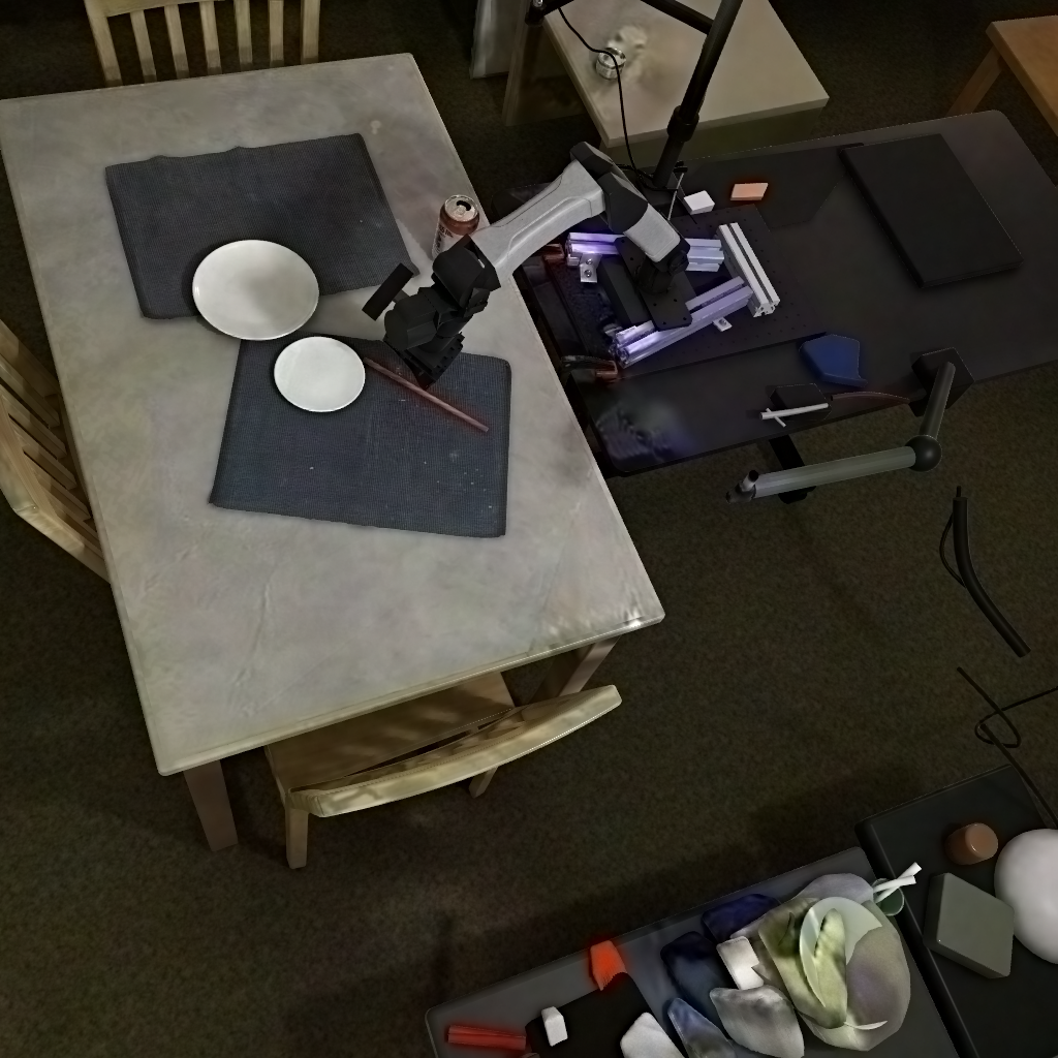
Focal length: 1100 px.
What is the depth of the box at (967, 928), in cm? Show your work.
Real span ≈ 12.5 cm
Edges: (952, 960), (986, 892)
Span in pixels = sqrt((986 - 952)^2 + (960 - 892)^2) = 76 px
Depth = focal length * real span / span in pixels = 1100 * 12.5 / 76 = 180.9 cm
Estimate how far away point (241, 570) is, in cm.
156.0
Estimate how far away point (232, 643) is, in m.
1.511
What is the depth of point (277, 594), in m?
1.554
